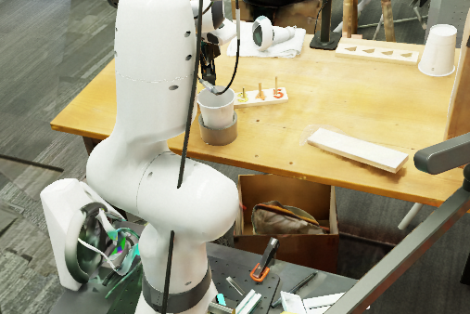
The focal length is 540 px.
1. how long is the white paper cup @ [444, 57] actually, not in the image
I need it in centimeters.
13
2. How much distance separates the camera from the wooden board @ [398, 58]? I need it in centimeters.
142
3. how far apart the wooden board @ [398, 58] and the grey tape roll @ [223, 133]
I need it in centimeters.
55
